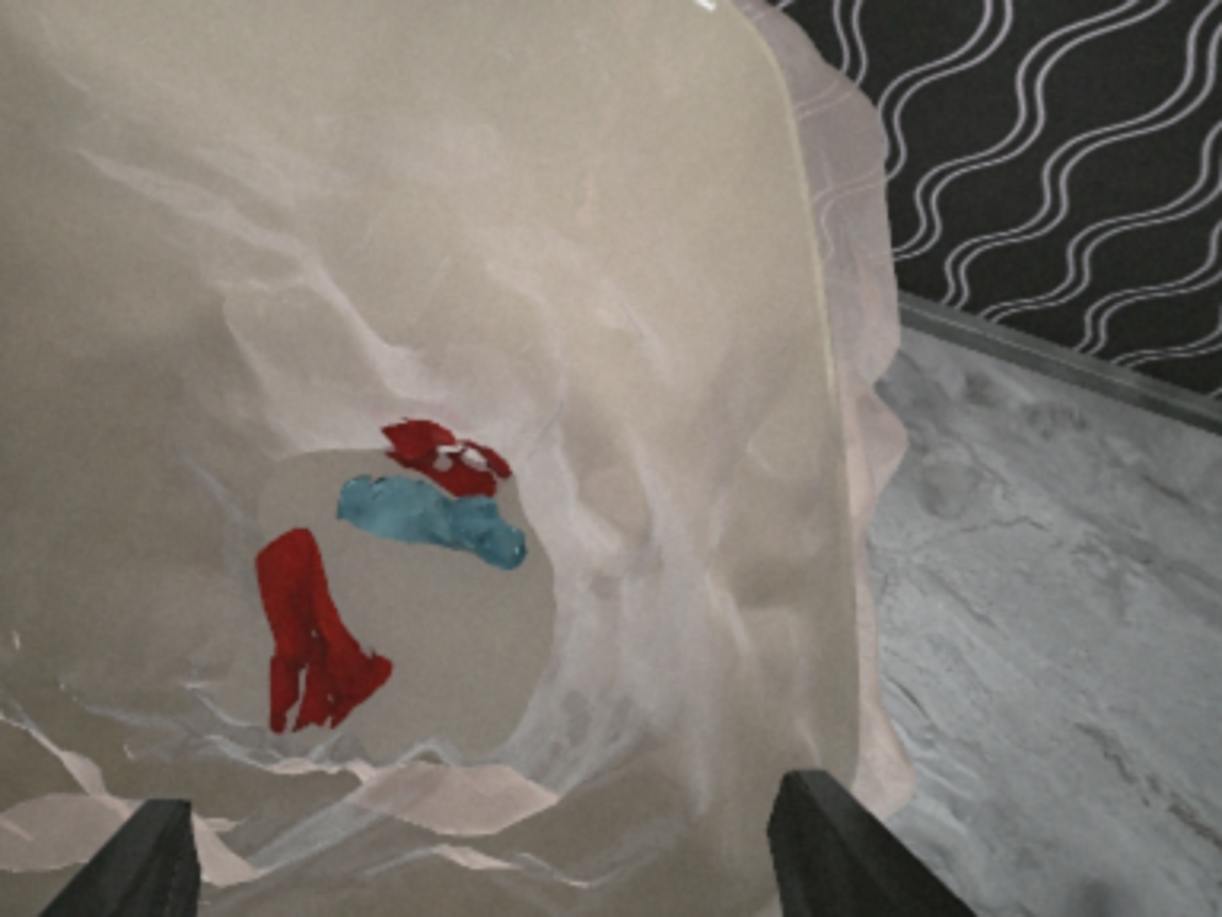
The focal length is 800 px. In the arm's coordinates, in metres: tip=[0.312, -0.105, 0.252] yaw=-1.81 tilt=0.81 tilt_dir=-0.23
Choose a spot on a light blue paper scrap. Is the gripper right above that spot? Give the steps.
Light blue paper scrap: at (408, 514)
Where the gripper would land: (478, 733)
Gap right in the image: about -0.030 m
Gap up in the image: about 0.095 m
Image right, in the arm's axes = (cos(yaw), sin(yaw)) = (cos(-1.81), sin(-1.81)) = (-0.237, -0.972)
Image up, in the arm's axes = (-sin(yaw), cos(yaw)) = (0.972, -0.237)
Move = gap right * image right + gap up * image up = -0.030 * (-0.237, -0.972) + 0.095 * (0.972, -0.237) = (0.099, 0.007) m
Target = tip + move = (0.312, -0.105) + (0.099, 0.007) = (0.411, -0.098) m
Length of the move = sqrt(0.099^2 + 0.007^2) = 0.099 m
Lined up (within 0.02 m)? 0.099 >= 0.02, so no
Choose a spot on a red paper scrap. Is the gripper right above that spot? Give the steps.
Red paper scrap: at (408, 450)
Where the gripper would land: (478, 733)
Gap right in the image: about -0.031 m
Gap up in the image: about 0.125 m
Image right, in the arm's axes = (cos(yaw), sin(yaw)) = (cos(-1.81), sin(-1.81)) = (-0.237, -0.972)
Image up, in the arm's axes = (-sin(yaw), cos(yaw)) = (0.972, -0.237)
Move = gap right * image right + gap up * image up = -0.031 * (-0.237, -0.972) + 0.125 * (0.972, -0.237) = (0.129, 0.001) m
Target = tip + move = (0.312, -0.105) + (0.129, 0.001) = (0.441, -0.104) m
Length of the move = sqrt(0.129^2 + 0.001^2) = 0.129 m
Lined up (within 0.02 m)? 0.129 >= 0.02, so no
